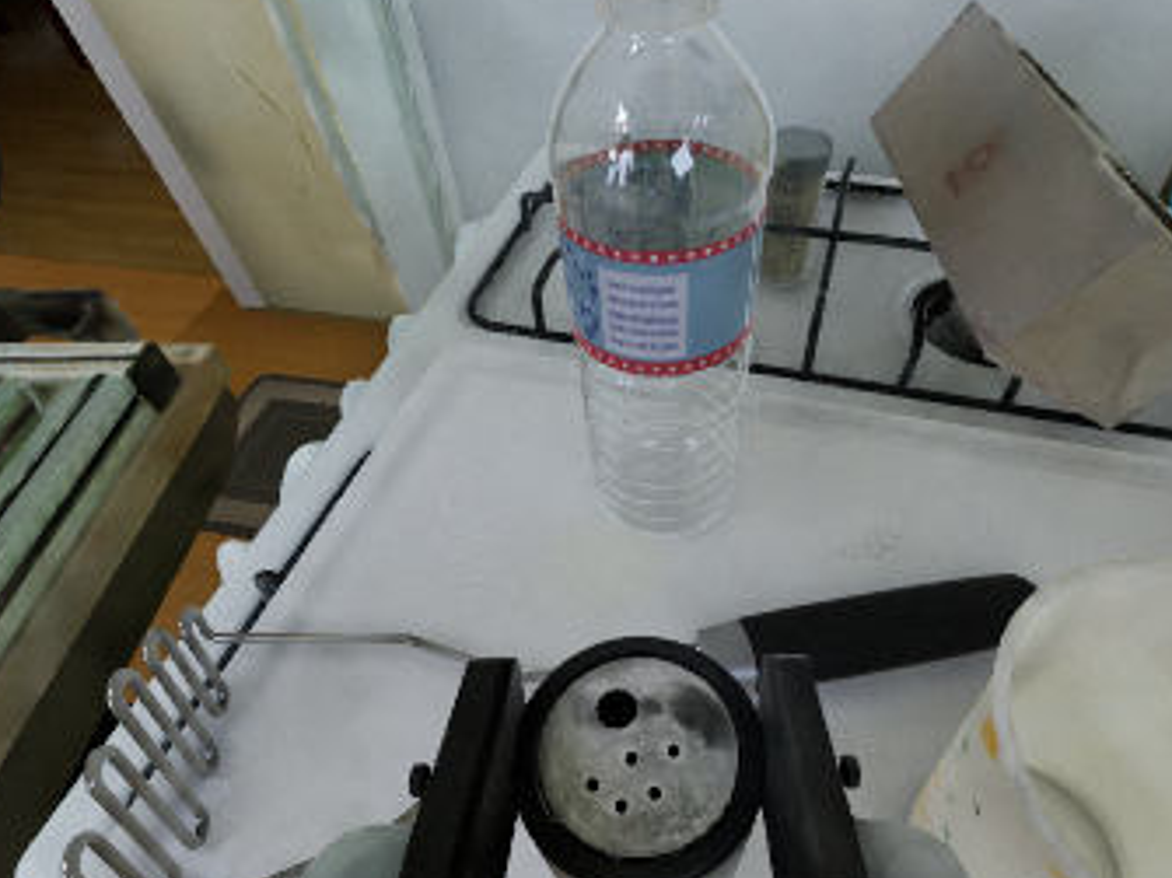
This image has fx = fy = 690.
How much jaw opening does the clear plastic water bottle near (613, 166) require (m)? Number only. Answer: 0.058
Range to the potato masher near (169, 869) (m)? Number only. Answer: 0.208
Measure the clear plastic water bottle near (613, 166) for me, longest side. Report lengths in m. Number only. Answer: 0.169
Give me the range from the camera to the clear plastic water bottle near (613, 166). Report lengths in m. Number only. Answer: 0.168
